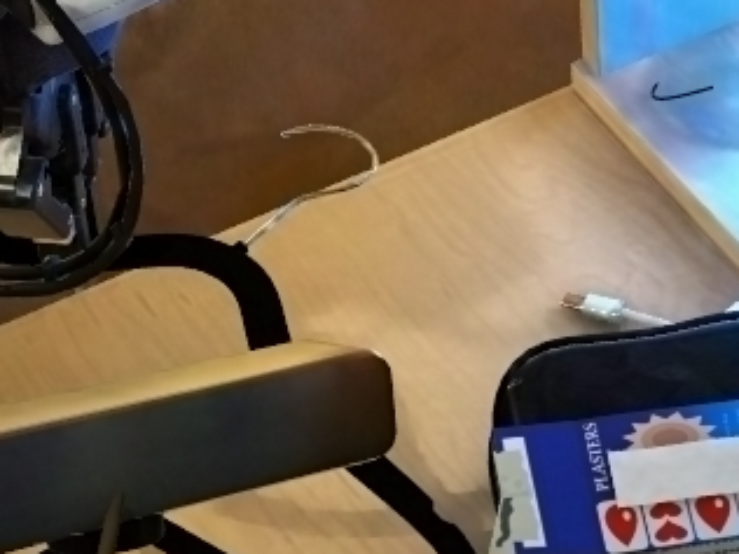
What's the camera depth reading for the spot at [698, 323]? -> Judging by eye, the spot at [698, 323] is 1.35 m from the camera.
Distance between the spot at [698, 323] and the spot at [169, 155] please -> distance from the spot at [698, 323] to the spot at [169, 155] is roughly 0.50 m
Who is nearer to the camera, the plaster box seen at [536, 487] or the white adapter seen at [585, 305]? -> Depth-wise, of the plaster box seen at [536, 487] and the white adapter seen at [585, 305], the nearer is the plaster box.
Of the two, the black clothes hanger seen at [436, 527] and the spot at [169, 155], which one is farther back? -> Between the black clothes hanger seen at [436, 527] and the spot at [169, 155], the one lying at greater depth is the spot at [169, 155].
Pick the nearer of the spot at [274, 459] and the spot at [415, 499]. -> From the camera's viewpoint, the closer of the spot at [274, 459] and the spot at [415, 499] is the spot at [274, 459].
